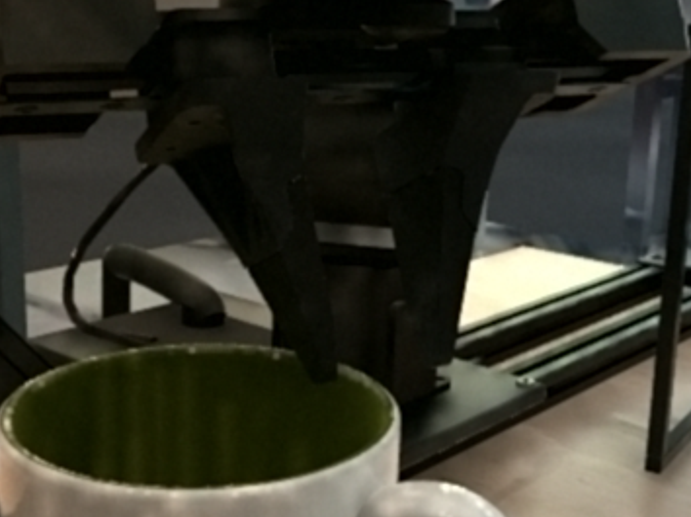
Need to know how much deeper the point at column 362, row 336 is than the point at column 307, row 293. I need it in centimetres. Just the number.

17.2

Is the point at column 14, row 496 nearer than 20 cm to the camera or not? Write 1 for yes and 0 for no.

0

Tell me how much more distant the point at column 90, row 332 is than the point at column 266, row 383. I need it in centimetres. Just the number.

22.7

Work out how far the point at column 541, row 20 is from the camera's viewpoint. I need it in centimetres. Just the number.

31.1

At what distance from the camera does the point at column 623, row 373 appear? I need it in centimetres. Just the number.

59.8

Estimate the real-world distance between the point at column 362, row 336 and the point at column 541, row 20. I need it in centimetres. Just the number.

17.0

